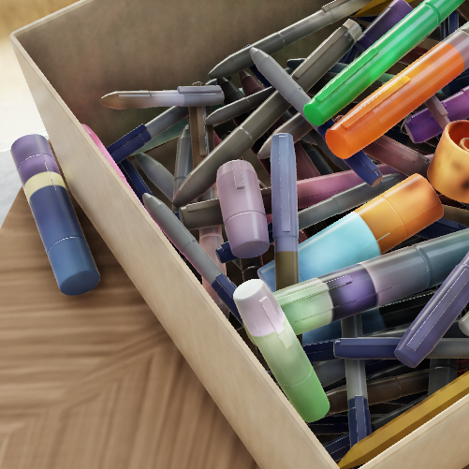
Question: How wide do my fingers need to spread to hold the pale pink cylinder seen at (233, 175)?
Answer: 0.015 m

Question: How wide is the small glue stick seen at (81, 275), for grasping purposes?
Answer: 0.018 m

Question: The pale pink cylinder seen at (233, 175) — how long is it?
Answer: 0.037 m

